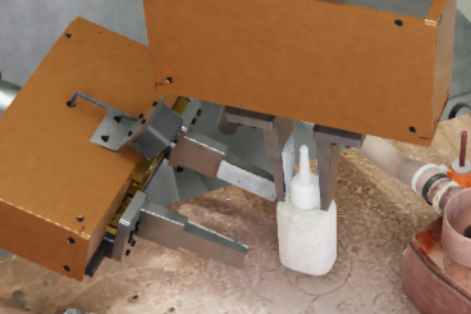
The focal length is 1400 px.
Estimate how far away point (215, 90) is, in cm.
75.1
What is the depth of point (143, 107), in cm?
85.0
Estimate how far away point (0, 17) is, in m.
1.203
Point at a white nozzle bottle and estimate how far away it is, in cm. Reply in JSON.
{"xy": [311, 226], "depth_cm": 82.0}
